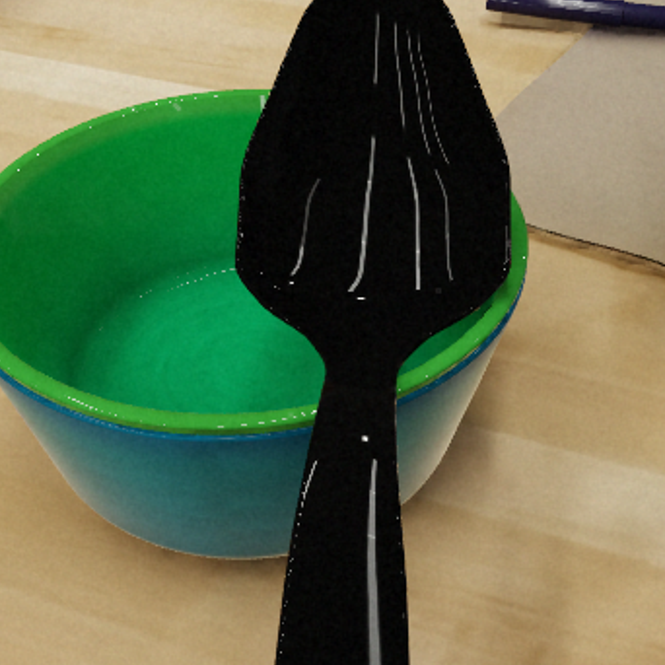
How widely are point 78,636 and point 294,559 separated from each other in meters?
0.071

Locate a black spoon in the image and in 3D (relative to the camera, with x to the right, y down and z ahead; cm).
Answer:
(403, 123), at (1.5, -4.3, 21.9)

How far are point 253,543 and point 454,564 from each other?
43 millimetres

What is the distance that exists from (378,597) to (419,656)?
55 mm

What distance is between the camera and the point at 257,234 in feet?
0.703

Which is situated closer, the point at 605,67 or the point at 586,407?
the point at 586,407

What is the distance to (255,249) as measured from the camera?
213 mm

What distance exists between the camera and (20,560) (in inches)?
9.05

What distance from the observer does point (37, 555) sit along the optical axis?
231 millimetres

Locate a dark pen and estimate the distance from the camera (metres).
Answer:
(650, 20), 0.413 metres

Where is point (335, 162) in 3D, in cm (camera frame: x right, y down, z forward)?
(0.1, -3.5, 22.1)

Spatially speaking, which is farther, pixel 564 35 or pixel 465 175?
pixel 564 35

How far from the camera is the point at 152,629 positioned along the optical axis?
8.55 inches

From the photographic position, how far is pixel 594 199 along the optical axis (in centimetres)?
32.9

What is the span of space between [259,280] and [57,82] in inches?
8.54

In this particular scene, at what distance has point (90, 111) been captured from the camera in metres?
0.376

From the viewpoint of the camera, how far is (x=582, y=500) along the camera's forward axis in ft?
0.792

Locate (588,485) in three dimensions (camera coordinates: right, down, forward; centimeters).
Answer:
(5.8, 3.4, 24.5)

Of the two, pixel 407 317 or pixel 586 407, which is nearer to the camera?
pixel 407 317
